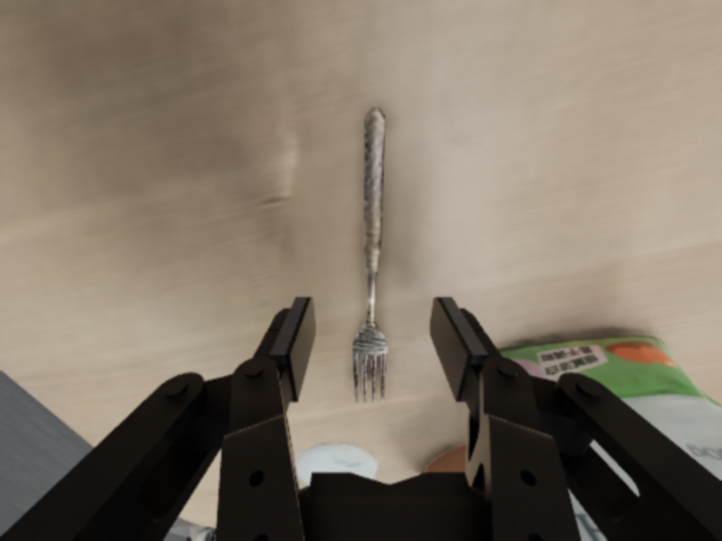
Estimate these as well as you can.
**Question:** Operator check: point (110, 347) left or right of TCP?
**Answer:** Left

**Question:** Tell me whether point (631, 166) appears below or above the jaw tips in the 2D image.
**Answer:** Above

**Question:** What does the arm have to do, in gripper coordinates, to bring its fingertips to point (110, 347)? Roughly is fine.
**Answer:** Left: 0.17 m; down: 0.05 m; forward: 0.04 m

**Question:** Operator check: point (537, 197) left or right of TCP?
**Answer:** Right

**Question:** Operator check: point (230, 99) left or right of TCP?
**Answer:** Left

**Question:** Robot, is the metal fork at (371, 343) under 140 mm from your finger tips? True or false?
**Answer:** True

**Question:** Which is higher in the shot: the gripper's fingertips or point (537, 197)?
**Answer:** Point (537, 197)

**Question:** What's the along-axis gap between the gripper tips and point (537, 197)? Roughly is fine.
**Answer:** About 0.04 m

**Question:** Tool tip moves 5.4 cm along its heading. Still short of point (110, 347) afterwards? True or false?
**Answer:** False

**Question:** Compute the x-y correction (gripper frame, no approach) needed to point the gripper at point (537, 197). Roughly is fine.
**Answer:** Right: 0.08 m; up: 0.05 m

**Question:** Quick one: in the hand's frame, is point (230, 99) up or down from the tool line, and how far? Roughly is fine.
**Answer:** Up: 0.09 m

